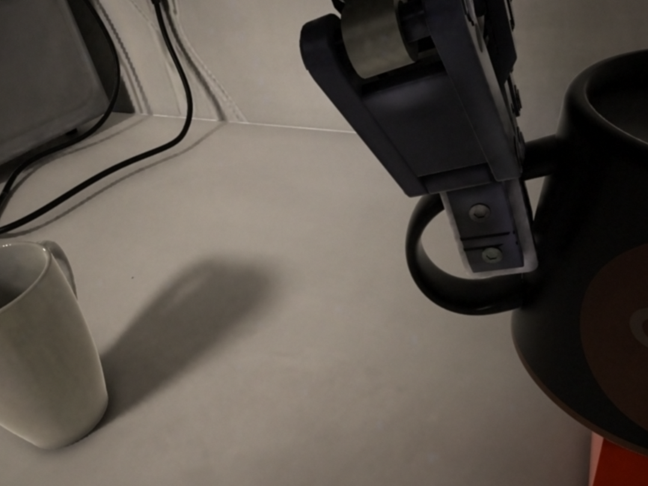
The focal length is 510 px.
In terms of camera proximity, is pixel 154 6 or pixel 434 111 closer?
pixel 434 111

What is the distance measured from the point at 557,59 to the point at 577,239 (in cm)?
34.7

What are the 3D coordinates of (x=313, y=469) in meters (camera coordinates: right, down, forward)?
(-0.005, 0.111, 0.252)

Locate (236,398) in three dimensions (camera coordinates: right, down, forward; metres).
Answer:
(-0.050, 0.089, 0.295)

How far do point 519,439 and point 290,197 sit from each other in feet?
0.96

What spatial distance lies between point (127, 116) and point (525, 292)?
2.358 ft

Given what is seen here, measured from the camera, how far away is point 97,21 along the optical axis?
2.172 ft

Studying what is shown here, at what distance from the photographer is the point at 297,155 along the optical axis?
21.56 inches

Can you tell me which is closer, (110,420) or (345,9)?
(345,9)

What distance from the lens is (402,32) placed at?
0.261ft

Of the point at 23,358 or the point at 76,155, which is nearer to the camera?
the point at 23,358

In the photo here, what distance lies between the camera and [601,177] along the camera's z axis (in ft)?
0.40

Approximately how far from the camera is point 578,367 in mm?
150

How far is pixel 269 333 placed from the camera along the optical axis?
0.33 metres

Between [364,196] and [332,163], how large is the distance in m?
0.08

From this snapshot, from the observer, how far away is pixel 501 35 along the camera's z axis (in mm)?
116

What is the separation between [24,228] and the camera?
51.4 cm
